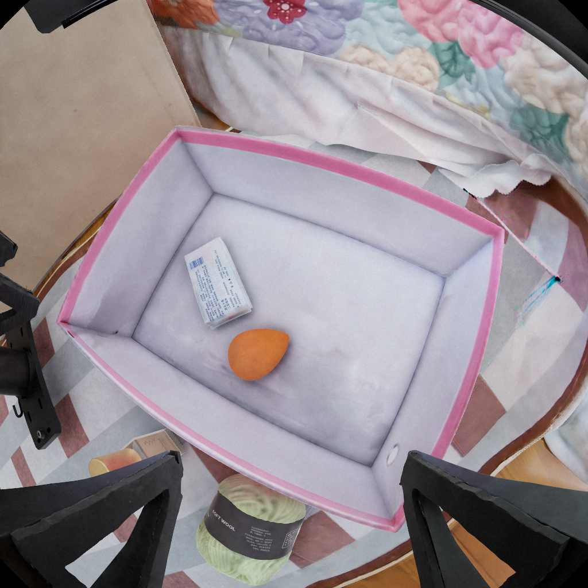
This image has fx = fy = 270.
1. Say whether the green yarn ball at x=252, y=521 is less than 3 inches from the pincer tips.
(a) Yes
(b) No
b
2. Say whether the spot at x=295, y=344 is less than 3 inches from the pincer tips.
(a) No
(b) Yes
a
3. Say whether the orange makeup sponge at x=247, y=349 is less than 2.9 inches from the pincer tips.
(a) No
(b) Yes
a
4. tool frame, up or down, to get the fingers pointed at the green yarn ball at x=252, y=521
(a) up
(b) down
b
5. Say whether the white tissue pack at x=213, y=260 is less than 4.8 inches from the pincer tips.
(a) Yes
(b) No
b
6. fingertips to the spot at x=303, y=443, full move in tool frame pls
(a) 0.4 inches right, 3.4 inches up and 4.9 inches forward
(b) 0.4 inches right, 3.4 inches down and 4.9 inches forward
b
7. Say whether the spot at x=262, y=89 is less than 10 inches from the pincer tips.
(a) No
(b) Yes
a
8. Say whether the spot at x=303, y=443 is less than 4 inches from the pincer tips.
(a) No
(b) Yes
a
